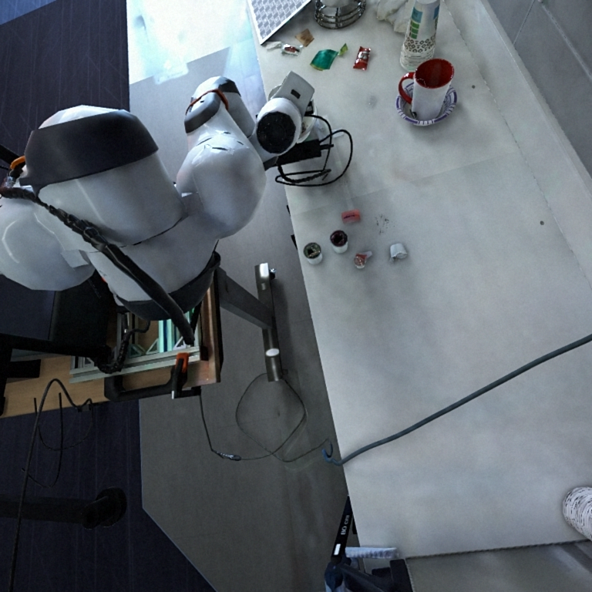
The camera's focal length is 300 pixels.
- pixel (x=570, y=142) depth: 623 mm
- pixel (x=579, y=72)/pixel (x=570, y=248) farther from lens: Pixel (x=570, y=248)
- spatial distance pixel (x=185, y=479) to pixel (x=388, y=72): 1912 mm
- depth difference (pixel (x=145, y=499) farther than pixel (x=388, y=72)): 669 mm
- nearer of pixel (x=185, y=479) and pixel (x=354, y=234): Pixel (x=354, y=234)
